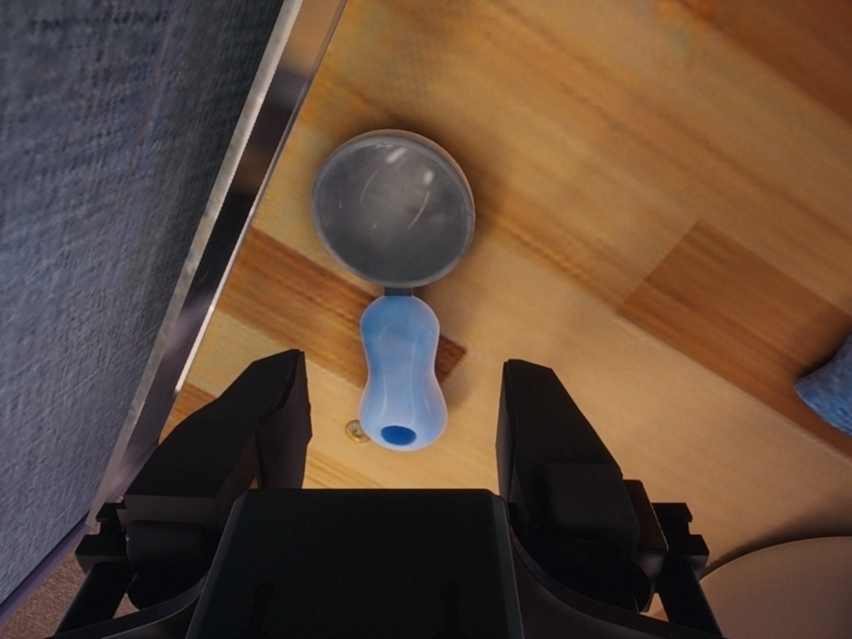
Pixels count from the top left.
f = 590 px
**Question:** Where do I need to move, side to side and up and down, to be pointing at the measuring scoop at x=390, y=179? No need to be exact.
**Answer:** 0 cm to the left / 4 cm up

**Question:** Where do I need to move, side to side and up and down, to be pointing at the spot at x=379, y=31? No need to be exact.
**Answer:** 0 cm to the left / 7 cm up

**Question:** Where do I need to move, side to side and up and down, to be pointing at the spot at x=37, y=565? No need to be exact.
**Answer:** 16 cm to the left / 14 cm down

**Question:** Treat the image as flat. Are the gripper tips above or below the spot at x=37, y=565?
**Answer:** above

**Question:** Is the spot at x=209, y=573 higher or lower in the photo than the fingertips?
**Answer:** lower

